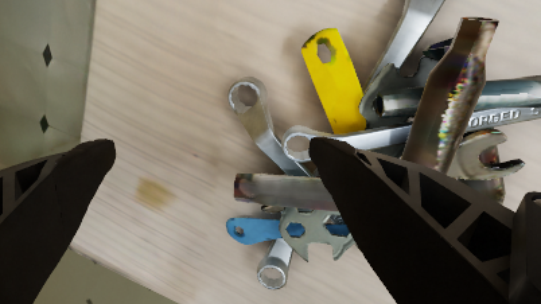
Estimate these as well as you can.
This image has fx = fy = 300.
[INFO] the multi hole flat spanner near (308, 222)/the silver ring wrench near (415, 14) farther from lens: The multi hole flat spanner.
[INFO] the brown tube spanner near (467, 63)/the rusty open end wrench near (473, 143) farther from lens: The rusty open end wrench.
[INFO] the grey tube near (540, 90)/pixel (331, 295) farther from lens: Pixel (331, 295).
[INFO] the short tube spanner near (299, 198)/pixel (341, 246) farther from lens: Pixel (341, 246).
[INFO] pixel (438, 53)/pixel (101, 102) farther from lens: Pixel (101, 102).
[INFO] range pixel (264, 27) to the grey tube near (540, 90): 14 centimetres.
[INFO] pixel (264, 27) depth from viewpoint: 20 centimetres.
